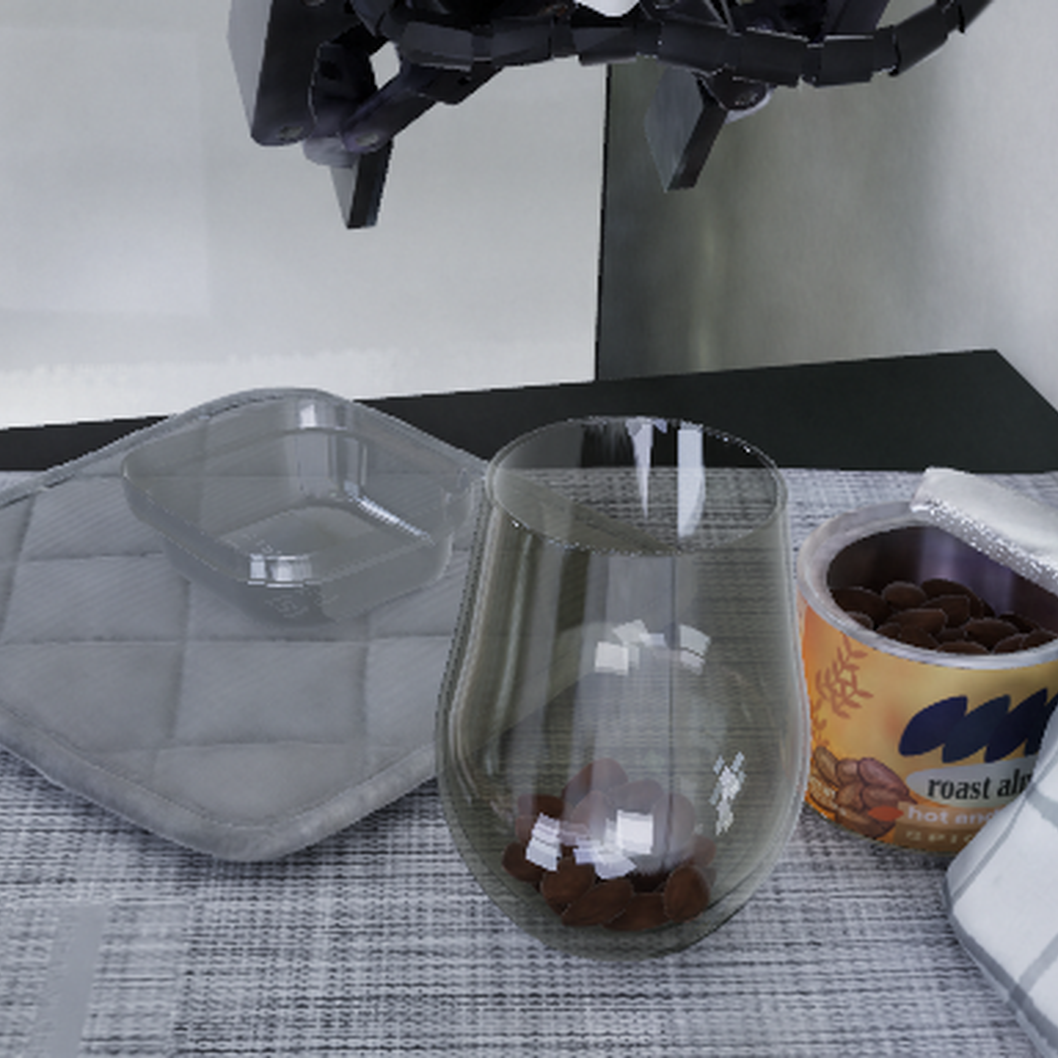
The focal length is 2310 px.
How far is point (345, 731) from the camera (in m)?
0.64
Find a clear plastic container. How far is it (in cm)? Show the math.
Pixel: (230, 513)
Endpoints: (165, 557), (463, 465)
Size in pixels = sqrt((463 - 165)^2 + (557 - 465)^2) = 312 px
Real size ≈ 9.4 cm
Distance from the camera = focal length * real size / size in pixels = 2310 * 9.4 / 312 = 69.6 cm
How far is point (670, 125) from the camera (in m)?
0.56
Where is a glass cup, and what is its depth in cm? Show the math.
Pixel: (657, 772)
Endpoints: (622, 416), (622, 961)
Size in pixels = 961 - 416 = 545 px
Real size ≈ 13.0 cm
Distance from the camera = focal length * real size / size in pixels = 2310 * 13.0 / 545 = 55.1 cm
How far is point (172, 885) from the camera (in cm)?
59.1
